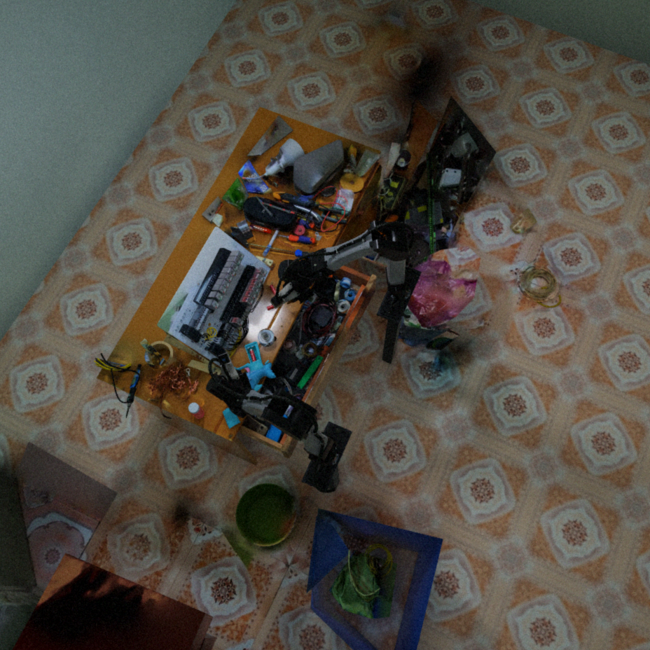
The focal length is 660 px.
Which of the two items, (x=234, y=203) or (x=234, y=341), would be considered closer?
(x=234, y=341)

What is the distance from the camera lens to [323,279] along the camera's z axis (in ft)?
6.649

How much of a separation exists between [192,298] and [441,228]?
1423 millimetres

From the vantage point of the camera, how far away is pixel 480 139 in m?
3.362

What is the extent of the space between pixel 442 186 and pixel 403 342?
0.870m

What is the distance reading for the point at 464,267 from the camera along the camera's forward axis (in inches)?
109.01

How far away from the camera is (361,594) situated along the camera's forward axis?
90.74 inches

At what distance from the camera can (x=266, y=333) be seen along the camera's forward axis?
224.3 centimetres

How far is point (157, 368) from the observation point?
2190 millimetres

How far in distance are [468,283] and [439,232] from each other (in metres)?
0.447

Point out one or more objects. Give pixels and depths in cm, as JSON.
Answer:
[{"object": "pink plastic bag", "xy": [441, 276], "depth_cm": 276.2}, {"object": "wooden drawer", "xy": [333, 349], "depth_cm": 228.4}, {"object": "white relay panel", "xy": [203, 312], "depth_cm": 211.7}, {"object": "green basin", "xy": [268, 510], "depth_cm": 275.3}, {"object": "white lamp", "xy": [278, 161], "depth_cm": 241.7}]

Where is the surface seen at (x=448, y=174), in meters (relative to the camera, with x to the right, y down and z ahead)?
(0.606, -0.740, 3.215)

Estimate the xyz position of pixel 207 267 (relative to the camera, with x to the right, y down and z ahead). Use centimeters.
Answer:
(-38.4, -18.7, 215.5)

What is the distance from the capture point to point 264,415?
1.736 meters

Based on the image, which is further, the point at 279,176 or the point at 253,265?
the point at 279,176

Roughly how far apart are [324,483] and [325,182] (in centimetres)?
109.7

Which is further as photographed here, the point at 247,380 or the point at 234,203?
the point at 234,203

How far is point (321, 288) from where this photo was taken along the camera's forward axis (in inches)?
95.97
